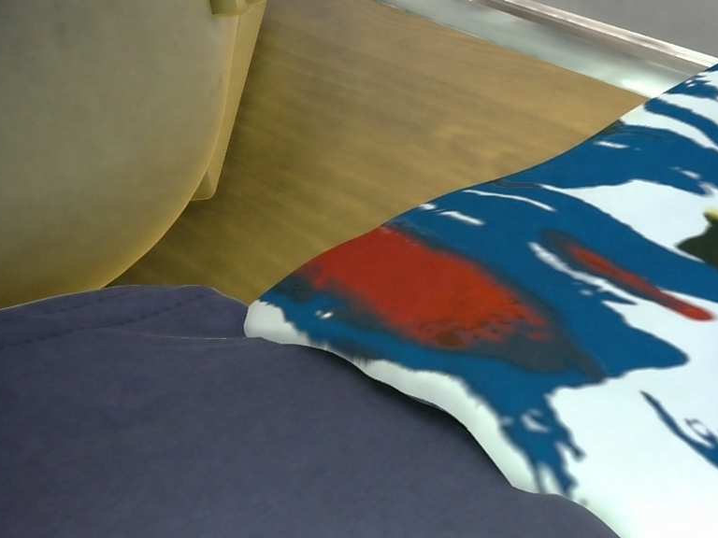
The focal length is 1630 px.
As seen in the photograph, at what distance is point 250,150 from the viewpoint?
47.6 centimetres

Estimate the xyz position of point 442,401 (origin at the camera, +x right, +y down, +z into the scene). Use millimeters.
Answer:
(14, 22, 272)

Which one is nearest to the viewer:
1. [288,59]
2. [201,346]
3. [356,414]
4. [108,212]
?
[356,414]

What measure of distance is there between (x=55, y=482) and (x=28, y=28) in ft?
0.31

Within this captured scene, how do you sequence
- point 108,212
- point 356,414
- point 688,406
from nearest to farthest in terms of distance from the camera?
1. point 688,406
2. point 356,414
3. point 108,212

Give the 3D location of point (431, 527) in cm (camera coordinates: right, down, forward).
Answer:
(1.1, 4.0, 25.0)

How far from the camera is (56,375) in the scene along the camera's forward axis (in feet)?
1.01

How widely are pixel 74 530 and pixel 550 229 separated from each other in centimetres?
11.3

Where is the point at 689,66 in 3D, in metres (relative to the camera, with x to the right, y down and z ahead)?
(0.108, -0.066, 0.532)

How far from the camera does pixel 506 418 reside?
26.0 cm

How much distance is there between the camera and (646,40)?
21.41 inches

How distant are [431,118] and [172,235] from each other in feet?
0.30

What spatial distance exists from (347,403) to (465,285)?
0.113ft

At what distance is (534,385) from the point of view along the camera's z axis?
0.27m

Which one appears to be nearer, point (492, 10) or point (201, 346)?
point (201, 346)

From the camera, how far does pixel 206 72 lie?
1.235ft

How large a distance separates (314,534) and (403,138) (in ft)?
0.74

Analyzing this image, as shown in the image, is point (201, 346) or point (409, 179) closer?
point (201, 346)

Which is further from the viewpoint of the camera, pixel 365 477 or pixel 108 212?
pixel 108 212

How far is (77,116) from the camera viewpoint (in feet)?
1.11

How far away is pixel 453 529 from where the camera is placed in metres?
0.25

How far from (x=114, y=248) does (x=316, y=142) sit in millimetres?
122

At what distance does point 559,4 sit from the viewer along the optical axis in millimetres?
581
